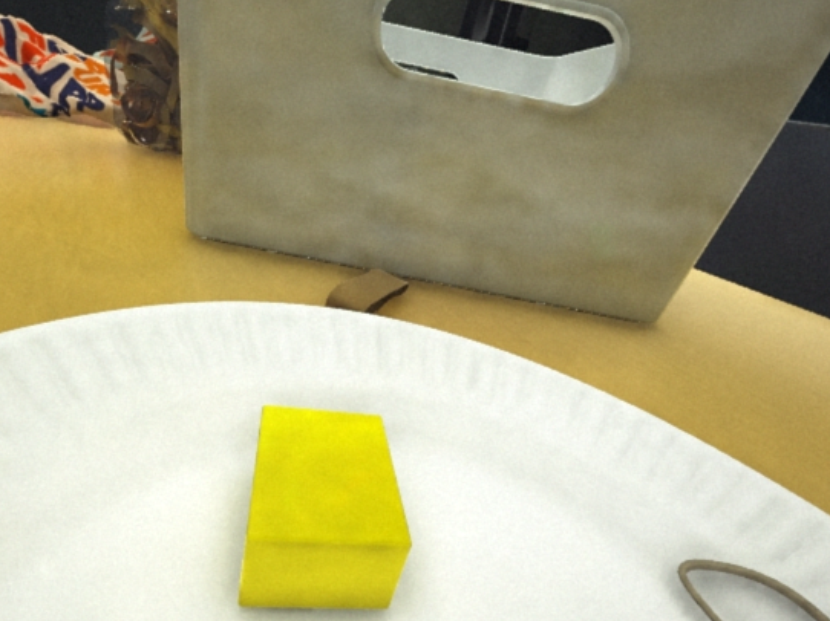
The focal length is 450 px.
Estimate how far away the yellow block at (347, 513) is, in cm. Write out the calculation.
Physical span ≈ 2.6 cm
Edges: (249, 505), (405, 519)
Span in the image = √((405 − 249)² + (519 − 505)²) = 157 px
Depth = focal length × physical span / span in the image = 450 × 2.6 / 157 = 7.5 cm
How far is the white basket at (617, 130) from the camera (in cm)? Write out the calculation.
Physical span ≈ 26.0 cm
Edges: (177, 17), (777, 134)
Span in the image = √((777 − 177)² + (134 − 17)²) = 611 px
Depth = focal length × physical span / span in the image = 450 × 26.0 / 611 = 19.1 cm
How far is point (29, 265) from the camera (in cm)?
17.5
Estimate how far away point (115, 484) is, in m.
0.091
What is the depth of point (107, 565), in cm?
7.8
